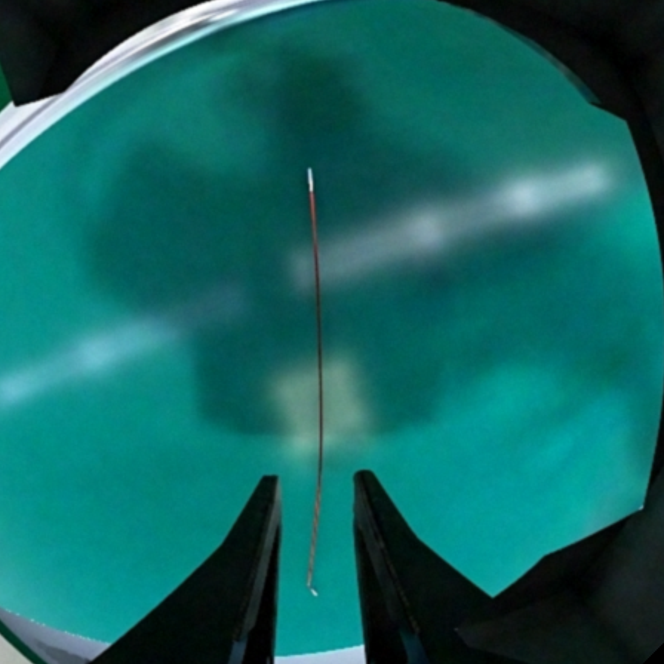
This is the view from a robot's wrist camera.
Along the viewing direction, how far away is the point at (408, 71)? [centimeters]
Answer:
It's 12.0 centimeters away.
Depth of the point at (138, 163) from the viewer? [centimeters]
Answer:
Roughly 12.2 centimeters.
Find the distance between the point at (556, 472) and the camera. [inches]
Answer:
I'd estimate 6.3 inches.
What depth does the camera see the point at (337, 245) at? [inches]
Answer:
Roughly 5.2 inches.
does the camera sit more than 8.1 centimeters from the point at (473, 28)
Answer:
yep
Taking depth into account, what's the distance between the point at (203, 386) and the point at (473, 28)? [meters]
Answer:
My estimate is 0.228 meters.
